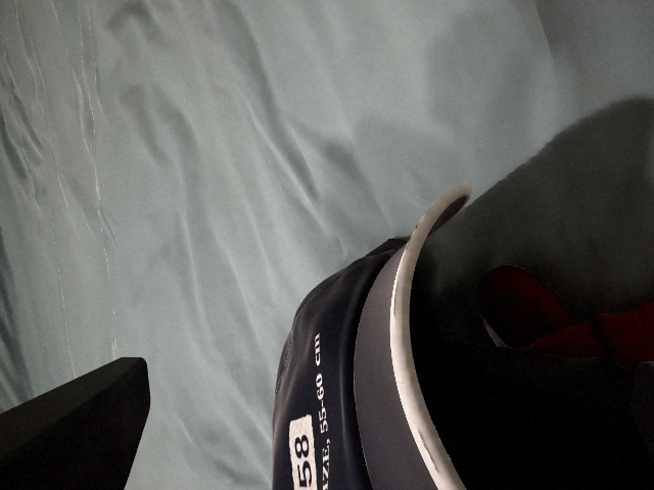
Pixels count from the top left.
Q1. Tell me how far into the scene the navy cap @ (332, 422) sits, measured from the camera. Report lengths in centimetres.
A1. 20.5 cm.

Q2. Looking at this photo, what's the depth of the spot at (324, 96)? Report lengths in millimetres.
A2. 323 mm.

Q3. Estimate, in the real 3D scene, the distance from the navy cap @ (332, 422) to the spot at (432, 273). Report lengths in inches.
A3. 4.8 in.

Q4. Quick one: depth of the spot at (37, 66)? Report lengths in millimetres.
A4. 847 mm.

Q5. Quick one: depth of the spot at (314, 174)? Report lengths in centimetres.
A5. 34.9 cm.

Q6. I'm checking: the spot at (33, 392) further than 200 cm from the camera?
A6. No.

